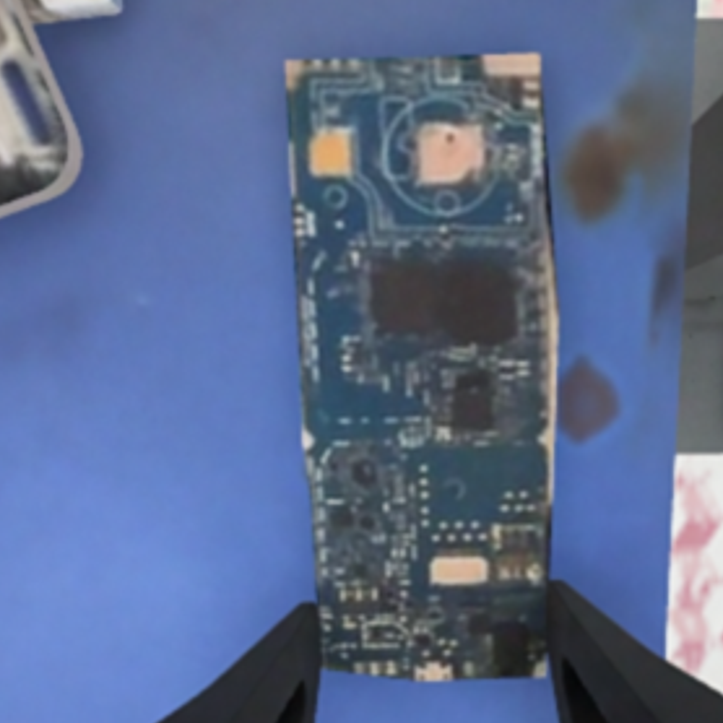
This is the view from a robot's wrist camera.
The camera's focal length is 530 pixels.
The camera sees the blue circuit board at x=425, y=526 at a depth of 10.3 cm.
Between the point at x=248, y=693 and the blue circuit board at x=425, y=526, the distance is 4.6 cm.
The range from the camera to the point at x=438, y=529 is 10.3 cm.
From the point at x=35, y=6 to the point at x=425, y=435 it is 10.2 cm.
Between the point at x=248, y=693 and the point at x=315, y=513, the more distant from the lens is the point at x=315, y=513.
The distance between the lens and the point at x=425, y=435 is 10.4 cm.
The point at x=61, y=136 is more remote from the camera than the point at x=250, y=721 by 4.2 cm.
